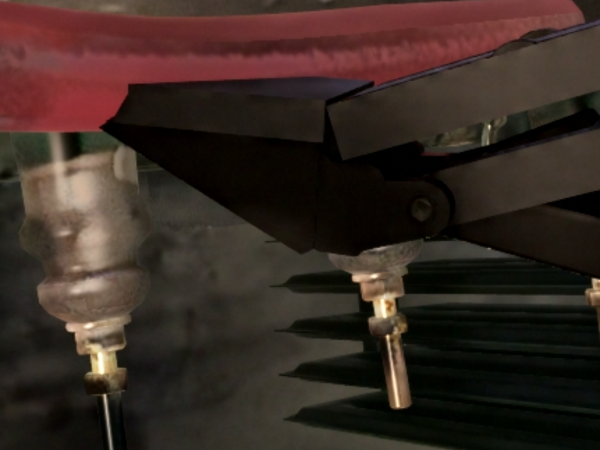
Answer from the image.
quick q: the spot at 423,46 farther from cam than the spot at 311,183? yes
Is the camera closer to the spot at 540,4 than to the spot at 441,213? no
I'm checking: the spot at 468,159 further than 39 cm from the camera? no
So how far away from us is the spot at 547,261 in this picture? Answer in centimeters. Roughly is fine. 18 cm
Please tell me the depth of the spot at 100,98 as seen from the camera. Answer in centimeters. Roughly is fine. 18 cm
